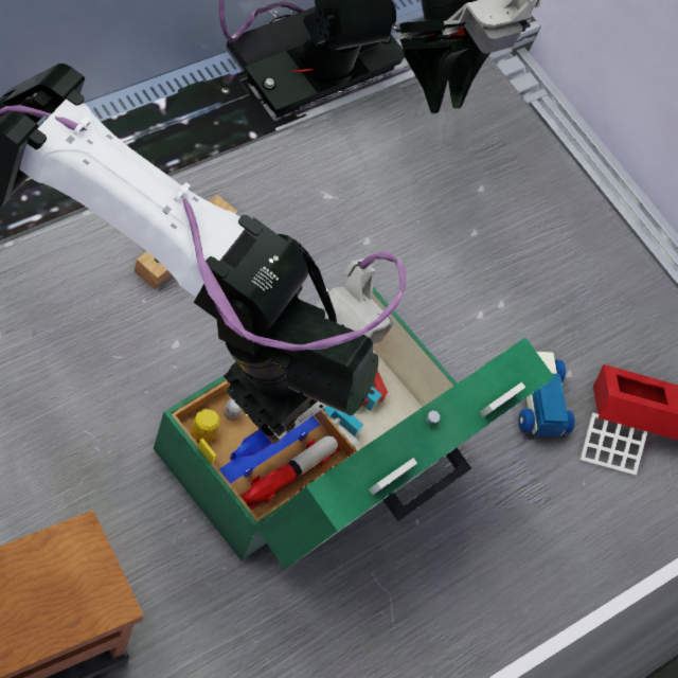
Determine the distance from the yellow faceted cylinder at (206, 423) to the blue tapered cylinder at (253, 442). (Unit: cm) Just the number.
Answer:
6
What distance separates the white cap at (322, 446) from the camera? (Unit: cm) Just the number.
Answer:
149
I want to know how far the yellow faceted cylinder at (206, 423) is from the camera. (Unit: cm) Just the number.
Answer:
146
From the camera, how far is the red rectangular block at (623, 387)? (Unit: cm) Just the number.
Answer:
169
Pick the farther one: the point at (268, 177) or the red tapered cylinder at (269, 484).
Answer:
point at (268, 177)
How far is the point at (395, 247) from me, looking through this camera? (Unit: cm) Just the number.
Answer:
173
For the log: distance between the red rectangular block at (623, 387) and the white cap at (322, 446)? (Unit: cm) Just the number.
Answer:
40
